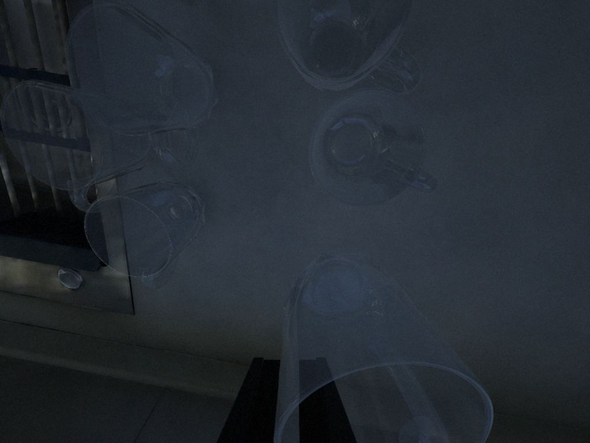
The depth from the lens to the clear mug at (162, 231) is 27 centimetres.
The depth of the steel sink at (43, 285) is 34 centimetres.
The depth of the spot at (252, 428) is 7 centimetres.
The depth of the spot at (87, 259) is 32 centimetres.
